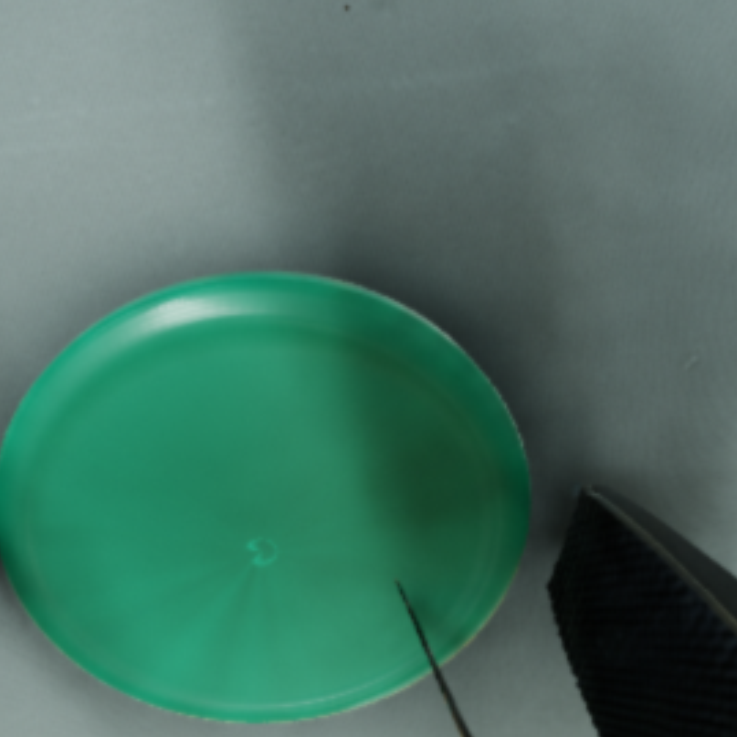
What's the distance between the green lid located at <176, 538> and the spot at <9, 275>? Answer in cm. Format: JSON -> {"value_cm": 5}
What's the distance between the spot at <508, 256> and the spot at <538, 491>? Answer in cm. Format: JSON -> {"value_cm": 4}
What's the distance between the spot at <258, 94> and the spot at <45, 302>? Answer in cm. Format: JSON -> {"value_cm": 4}
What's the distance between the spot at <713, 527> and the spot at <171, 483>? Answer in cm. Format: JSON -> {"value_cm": 11}
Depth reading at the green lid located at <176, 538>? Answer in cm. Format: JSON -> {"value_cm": 9}
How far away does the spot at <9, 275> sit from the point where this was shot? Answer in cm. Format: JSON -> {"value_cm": 7}
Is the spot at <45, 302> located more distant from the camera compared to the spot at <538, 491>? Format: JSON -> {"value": false}
